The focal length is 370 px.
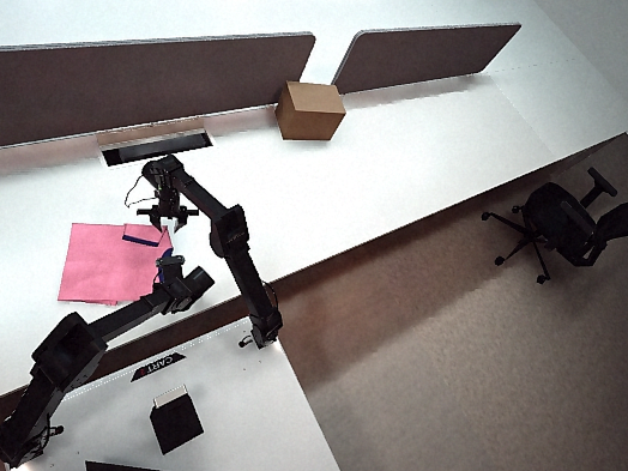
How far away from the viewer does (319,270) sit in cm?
218.9

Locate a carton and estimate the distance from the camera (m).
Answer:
[308,103], 1.429 m

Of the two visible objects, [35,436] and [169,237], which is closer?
[35,436]

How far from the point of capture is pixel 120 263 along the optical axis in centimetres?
105.4

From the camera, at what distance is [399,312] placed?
226.1 cm

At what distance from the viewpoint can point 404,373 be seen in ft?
6.846

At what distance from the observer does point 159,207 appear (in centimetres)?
103.2

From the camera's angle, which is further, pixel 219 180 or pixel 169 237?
pixel 219 180

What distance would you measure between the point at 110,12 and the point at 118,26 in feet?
0.273

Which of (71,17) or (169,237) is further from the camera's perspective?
(71,17)

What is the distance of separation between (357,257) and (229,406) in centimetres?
146.6

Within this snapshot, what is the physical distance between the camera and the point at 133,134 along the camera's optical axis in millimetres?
1253

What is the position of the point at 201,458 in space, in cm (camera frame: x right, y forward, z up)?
(-28.5, 92.2, -56.7)

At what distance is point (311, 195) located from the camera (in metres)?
1.443

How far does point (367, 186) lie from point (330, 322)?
2.808 ft

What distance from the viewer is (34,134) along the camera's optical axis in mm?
1098

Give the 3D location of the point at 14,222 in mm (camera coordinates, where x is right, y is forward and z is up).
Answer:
(-839, 1013, 37)

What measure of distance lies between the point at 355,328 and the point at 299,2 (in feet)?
5.916
